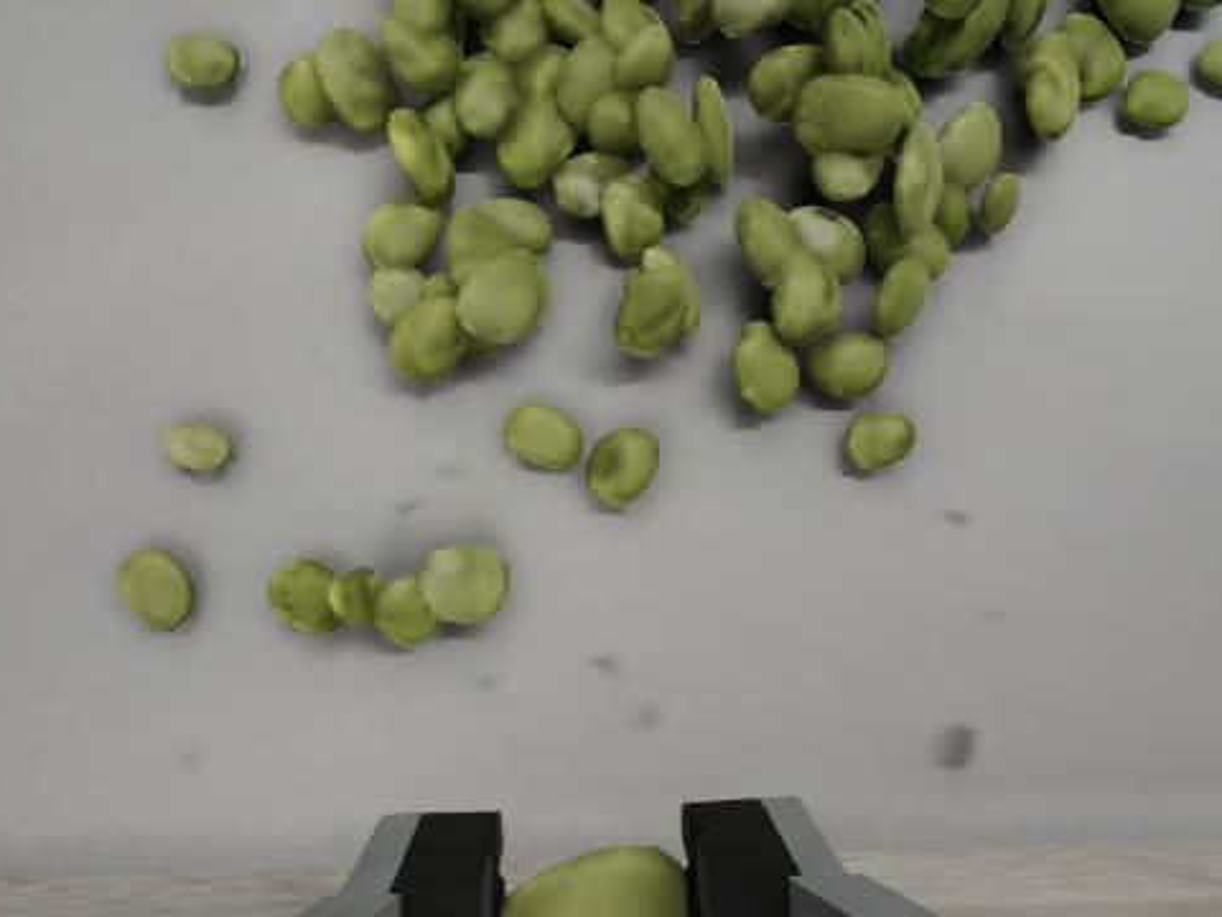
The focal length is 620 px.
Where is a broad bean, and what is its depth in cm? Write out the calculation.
Position in the image: (179, 54)
Edge pixels: (165, 62), (239, 62)
Size in the image = 239 - 165 = 74 px
Actual size ~ 1.9 cm
Distance = focal length * actual size / size in the image = 620 * 1.9 / 74 = 15.9 cm
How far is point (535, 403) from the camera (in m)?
0.166
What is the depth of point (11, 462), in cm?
17.2
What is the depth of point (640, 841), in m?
0.169
